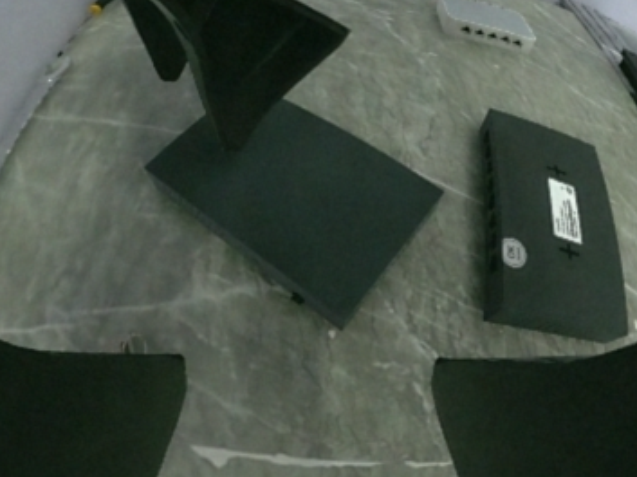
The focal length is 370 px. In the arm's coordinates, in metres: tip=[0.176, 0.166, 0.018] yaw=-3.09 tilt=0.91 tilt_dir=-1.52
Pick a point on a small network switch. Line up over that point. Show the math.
Small network switch: at (470, 18)
Spot straight below the gripper: (312, 383)
Gap right in the picture ~ 0.159 m
Gap up in the picture ~ 0.339 m
Picture right, in the arm's axes = (cos(yaw), sin(yaw)) = (cos(-3.09), sin(-3.09)) = (-0.999, -0.052)
Picture up, in the arm's axes = (-sin(yaw), cos(yaw)) = (0.052, -0.999)
Move = gap right * picture right + gap up * picture up = 0.159 * (-0.999, -0.052) + 0.339 * (0.052, -0.999) = (-0.141, -0.347) m
Goal = tip + move = (0.176, 0.166) + (-0.141, -0.347) = (0.035, -0.181) m
Length of the move = sqrt((-0.141)**2 + (-0.347)**2) = 0.375 m
Lined up to begin with (within 0.02 m)? 0.375 >= 0.02, so no
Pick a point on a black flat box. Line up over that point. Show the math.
Black flat box: at (309, 212)
Spot straight below the gripper: (312, 383)
Gap right in the picture ~ -0.002 m
Gap up in the picture ~ 0.087 m
Picture right, in the arm's axes = (cos(yaw), sin(yaw)) = (cos(-3.09), sin(-3.09)) = (-0.999, -0.052)
Picture up, in the arm's axes = (-sin(yaw), cos(yaw)) = (0.052, -0.999)
Move = gap right * picture right + gap up * picture up = -0.002 * (-0.999, -0.052) + 0.087 * (0.052, -0.999) = (0.007, -0.087) m
Goal = tip + move = (0.176, 0.166) + (0.007, -0.087) = (0.183, 0.079) m
Length of the move = sqrt(0.007**2 + (-0.087)**2) = 0.087 m
Lined up to begin with (within 0.02 m)? 0.087 >= 0.02, so no
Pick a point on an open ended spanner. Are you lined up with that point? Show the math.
Open ended spanner: at (26, 112)
Spot straight below the gripper: (312, 383)
Gap right in the picture ~ -0.299 m
Gap up in the picture ~ 0.246 m
Picture right, in the arm's axes = (cos(yaw), sin(yaw)) = (cos(-3.09), sin(-3.09)) = (-0.999, -0.052)
Picture up, in the arm's axes = (-sin(yaw), cos(yaw)) = (0.052, -0.999)
Move = gap right * picture right + gap up * picture up = -0.299 * (-0.999, -0.052) + 0.246 * (0.052, -0.999) = (0.311, -0.230) m
Goal = tip + move = (0.176, 0.166) + (0.311, -0.230) = (0.487, -0.064) m
Length of the move = sqrt(0.311**2 + (-0.230)**2) = 0.387 m
Lined up (within 0.02 m)? 0.387 >= 0.02, so no
